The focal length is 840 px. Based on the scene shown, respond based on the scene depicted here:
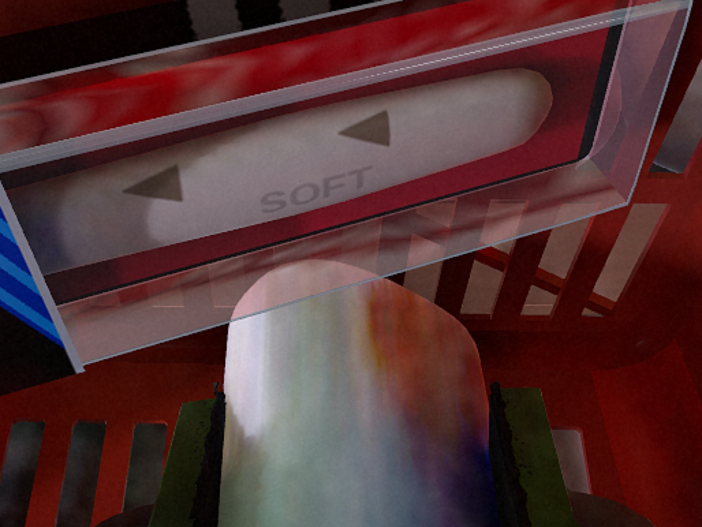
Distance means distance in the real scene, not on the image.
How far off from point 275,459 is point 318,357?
2.1 cm

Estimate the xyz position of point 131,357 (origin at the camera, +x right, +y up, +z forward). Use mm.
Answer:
(-55, -23, 210)

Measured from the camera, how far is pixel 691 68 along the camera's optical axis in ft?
0.486

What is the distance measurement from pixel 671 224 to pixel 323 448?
95mm

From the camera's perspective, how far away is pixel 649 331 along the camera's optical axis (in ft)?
0.689

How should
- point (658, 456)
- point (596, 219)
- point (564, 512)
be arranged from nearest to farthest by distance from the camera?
point (564, 512) → point (596, 219) → point (658, 456)

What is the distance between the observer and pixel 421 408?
14.9 cm

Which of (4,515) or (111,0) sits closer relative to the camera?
(111,0)

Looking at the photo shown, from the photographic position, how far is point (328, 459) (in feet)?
0.431

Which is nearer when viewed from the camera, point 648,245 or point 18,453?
point 648,245

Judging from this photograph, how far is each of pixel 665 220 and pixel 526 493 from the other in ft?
0.266

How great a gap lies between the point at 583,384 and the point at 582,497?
0.293ft

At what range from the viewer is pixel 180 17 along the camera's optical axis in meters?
0.107

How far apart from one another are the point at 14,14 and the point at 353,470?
3.60 inches

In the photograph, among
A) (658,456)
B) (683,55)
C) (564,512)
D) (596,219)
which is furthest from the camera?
(658,456)

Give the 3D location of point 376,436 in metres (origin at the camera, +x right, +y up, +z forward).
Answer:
(0.004, -0.028, 0.138)

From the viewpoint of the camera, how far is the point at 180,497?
0.416 ft

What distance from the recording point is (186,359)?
210mm

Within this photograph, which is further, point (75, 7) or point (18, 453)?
point (18, 453)

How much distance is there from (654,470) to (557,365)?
3.4 cm

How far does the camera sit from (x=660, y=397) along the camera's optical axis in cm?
20.5

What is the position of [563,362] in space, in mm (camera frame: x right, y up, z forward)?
(54, -25, 216)

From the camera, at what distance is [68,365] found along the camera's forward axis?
11.5 cm
